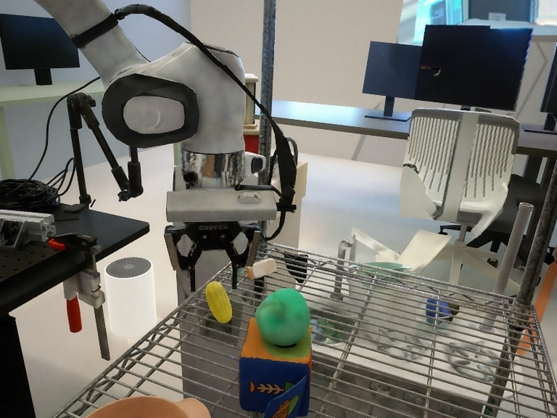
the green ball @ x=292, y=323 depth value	45.5 cm
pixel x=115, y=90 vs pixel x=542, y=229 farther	pixel x=542, y=229
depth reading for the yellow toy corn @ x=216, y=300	65.1 cm
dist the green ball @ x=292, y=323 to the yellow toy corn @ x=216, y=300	22.5 cm
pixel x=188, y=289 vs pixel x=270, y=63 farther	pixel x=188, y=289
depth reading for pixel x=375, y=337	106.3 cm
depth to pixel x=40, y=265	69.3 cm
